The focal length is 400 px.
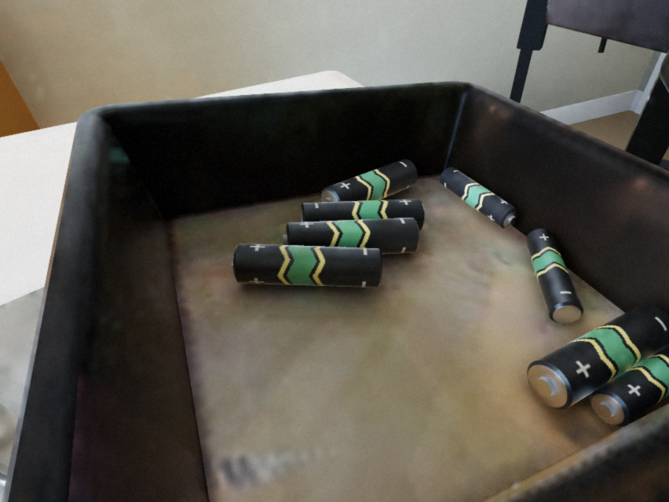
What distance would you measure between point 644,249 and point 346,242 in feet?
0.318

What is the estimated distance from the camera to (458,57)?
4.934 ft

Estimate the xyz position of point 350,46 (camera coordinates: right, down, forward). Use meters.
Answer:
(0.054, -0.667, 1.343)

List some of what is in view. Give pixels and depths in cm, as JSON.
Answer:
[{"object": "small battery", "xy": [552, 270], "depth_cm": 13.3}, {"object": "large battery", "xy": [405, 170], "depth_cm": 18.1}]

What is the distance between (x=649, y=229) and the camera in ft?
0.411

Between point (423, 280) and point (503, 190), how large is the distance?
0.220 feet

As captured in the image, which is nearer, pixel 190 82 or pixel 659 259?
pixel 659 259

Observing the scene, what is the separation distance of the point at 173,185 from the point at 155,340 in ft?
0.281

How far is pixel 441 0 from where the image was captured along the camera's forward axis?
53.57 inches

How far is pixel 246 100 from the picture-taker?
0.533ft

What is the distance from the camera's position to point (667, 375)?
99mm

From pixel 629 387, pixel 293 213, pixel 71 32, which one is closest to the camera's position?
pixel 629 387

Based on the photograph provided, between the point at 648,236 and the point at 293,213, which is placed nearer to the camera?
the point at 648,236

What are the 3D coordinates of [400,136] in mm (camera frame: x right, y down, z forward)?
(32, -54, 192)

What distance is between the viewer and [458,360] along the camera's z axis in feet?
0.368

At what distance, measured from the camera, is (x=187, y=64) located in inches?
47.57

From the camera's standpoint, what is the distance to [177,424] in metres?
0.084

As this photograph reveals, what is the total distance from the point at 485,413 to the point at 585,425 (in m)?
0.025
